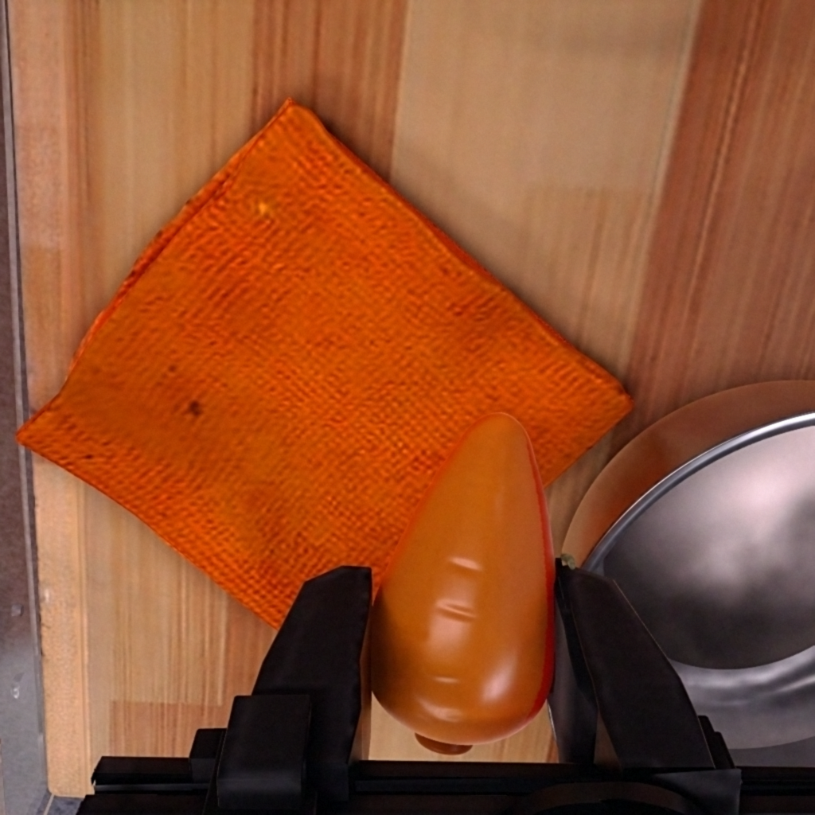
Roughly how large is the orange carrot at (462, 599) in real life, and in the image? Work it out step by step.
Actual size ≈ 5.2 cm
Endpoints: (461, 753), (465, 431)
Size in the image = √((465 − 461)² + (753 − 431)²) = 322 px
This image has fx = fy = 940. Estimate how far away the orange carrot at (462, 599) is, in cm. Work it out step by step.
Depth = focal length × actual size ÷ size in the image = 940 × 5.2 ÷ 322 = 15.2 cm
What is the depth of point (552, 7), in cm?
19.2
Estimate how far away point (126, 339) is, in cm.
20.1
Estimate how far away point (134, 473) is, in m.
0.211
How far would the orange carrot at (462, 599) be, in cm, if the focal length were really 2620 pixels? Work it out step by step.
Depth = focal length × actual size ÷ size in the image = 2620 × 5.2 ÷ 322 = 42.3 cm
